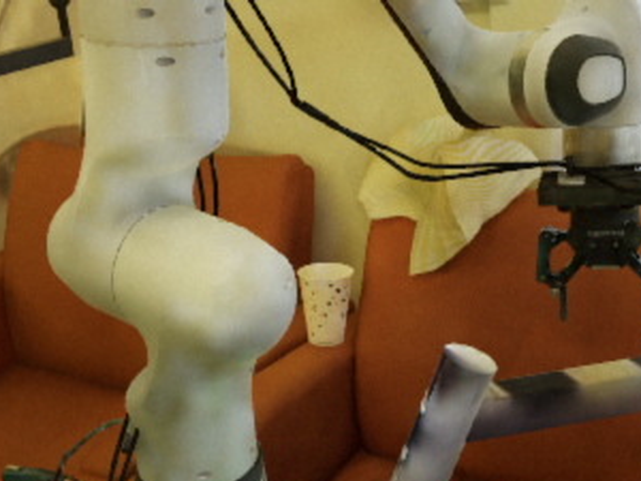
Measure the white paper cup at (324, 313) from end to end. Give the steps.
Actual size ~ 13.4 cm
Edge pixels: (324, 263), (324, 345)
Apparent size = 345 - 263 = 82 px
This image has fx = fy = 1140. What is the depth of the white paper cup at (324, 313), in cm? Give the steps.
Distance from the camera = focal length * actual size / apparent size = 1140 * 13.4 / 82 = 186.3 cm
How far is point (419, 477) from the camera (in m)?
0.700
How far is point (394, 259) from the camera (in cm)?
177.0
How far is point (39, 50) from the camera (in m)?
1.401
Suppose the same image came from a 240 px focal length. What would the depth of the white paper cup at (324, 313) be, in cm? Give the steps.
Distance from the camera = focal length * actual size / apparent size = 240 * 13.4 / 82 = 39.2 cm
